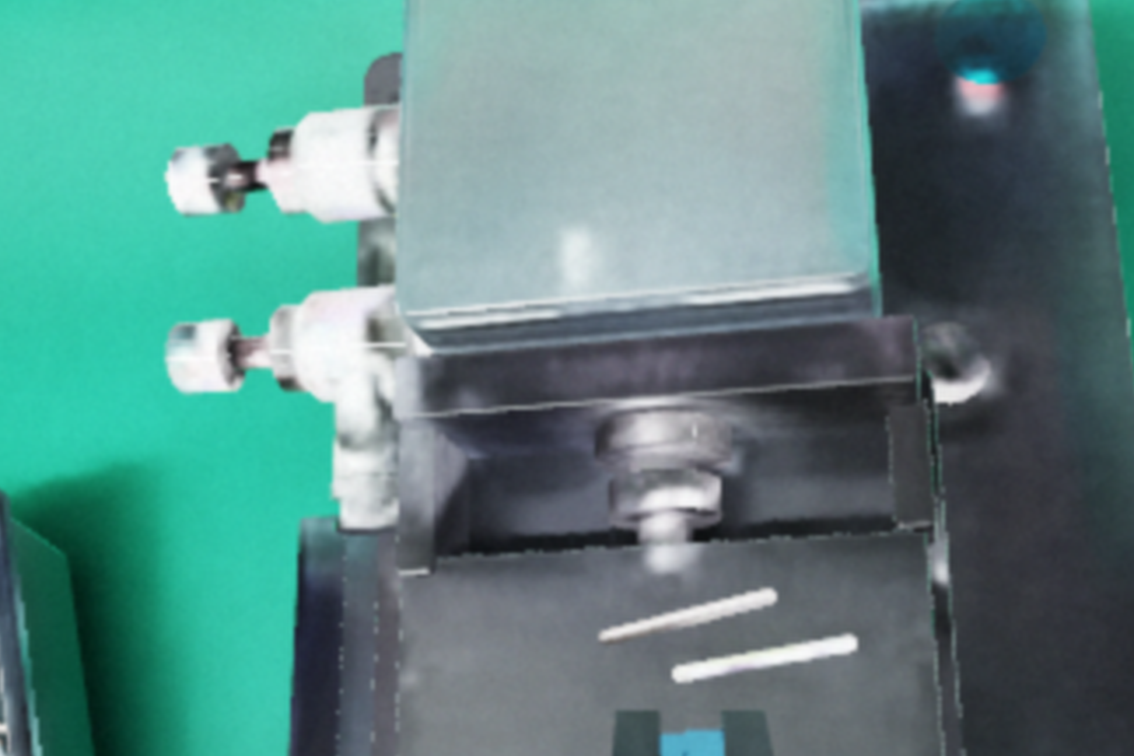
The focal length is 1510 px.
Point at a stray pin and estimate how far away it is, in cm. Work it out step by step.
Pixel: (649, 624)
Opposite edges: (598, 640), (773, 595)
Apparent span = √((773 - 598)² + (640 - 595)²) = 181 px
Actual span ≈ 2.5 cm
Depth = focal length · actual span / apparent span = 1510 · 2.5 / 181 = 20.9 cm
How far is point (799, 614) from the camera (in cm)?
20.7
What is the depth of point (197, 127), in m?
0.40
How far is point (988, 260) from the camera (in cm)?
29.2
